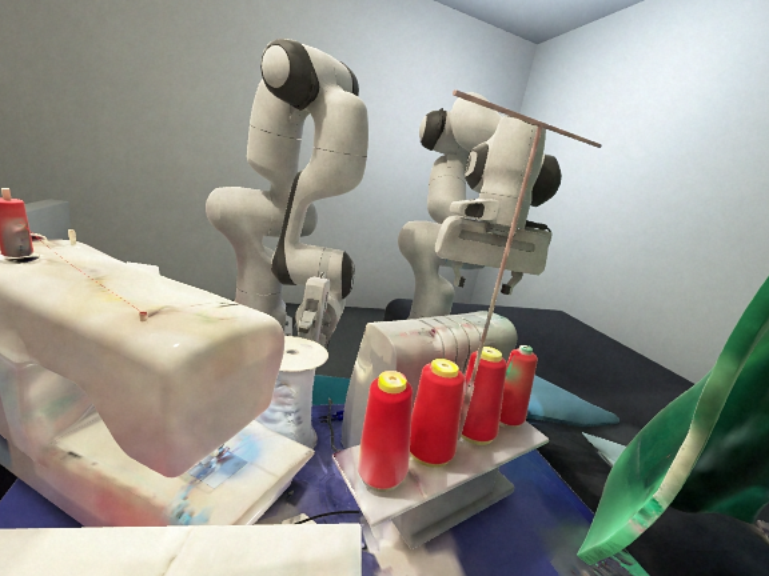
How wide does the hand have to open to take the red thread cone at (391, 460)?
Approximately 5.2cm.

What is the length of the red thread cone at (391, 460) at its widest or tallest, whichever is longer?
It's about 13.1cm long.

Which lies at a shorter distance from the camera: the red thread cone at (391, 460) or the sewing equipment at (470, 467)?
Looks like the red thread cone.

